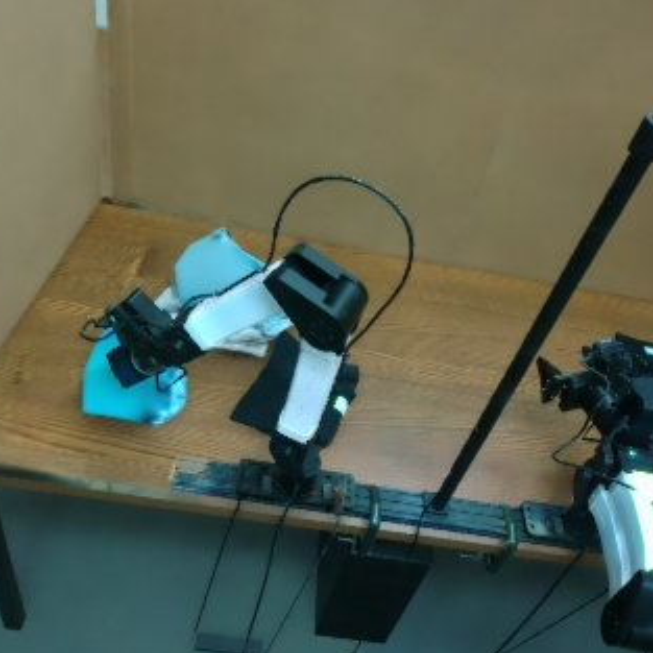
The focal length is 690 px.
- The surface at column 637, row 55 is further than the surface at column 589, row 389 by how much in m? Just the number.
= 0.30
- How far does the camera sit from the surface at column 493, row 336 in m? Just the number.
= 1.59
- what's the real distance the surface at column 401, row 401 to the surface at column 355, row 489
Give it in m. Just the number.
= 0.27
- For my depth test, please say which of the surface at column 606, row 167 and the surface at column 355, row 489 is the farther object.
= surface at column 606, row 167
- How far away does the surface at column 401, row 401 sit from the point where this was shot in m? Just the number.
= 1.38
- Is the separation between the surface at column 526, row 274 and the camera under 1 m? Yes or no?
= No.
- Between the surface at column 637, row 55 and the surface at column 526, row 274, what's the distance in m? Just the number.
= 0.53
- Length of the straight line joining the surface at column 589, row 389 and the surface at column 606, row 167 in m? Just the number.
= 0.67
